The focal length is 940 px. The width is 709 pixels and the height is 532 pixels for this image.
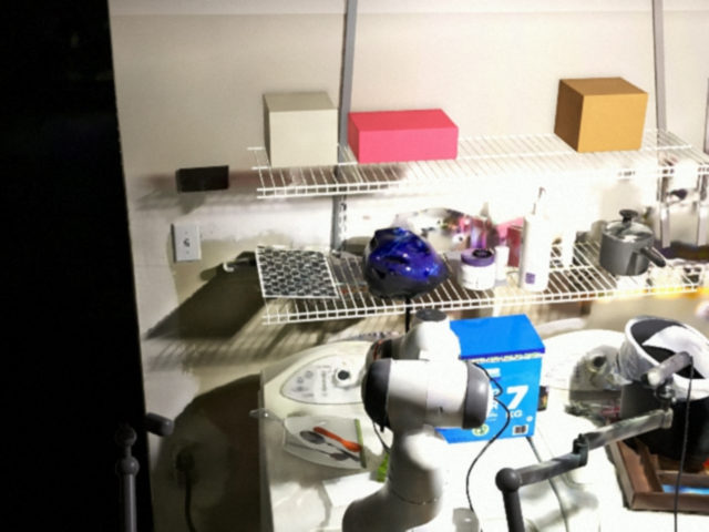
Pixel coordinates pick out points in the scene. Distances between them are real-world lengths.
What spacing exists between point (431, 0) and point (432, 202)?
0.566m

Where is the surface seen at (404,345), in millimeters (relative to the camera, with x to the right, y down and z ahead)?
(88, 138, 1640)

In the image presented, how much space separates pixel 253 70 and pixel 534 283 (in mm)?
929

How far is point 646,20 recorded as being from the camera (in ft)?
8.415

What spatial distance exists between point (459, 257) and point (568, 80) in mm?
578

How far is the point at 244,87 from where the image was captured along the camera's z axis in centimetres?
245.0

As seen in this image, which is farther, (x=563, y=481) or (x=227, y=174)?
(x=227, y=174)

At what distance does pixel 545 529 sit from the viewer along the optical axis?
2.191 m

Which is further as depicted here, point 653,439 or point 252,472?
point 252,472

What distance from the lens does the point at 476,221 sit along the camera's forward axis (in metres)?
2.679

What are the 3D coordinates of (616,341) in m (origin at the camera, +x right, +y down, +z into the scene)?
(0.736, 0.213, 2.638)

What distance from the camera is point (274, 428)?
8.102 feet

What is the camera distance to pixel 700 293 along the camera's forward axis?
2992 mm

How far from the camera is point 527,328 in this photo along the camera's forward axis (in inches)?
94.78

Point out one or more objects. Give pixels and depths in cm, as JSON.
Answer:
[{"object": "blue helmet", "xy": [402, 256], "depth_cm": 244.6}, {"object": "box", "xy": [309, 115], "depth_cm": 232.0}, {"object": "dustpan", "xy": [345, 431], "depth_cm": 246.0}, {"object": "tall white bottle", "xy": [538, 232], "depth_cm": 244.2}, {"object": "checkered board", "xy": [273, 265], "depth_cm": 252.5}]

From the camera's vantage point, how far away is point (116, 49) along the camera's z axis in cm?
235.3

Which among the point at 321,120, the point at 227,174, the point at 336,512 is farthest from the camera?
the point at 227,174

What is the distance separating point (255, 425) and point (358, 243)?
676 millimetres
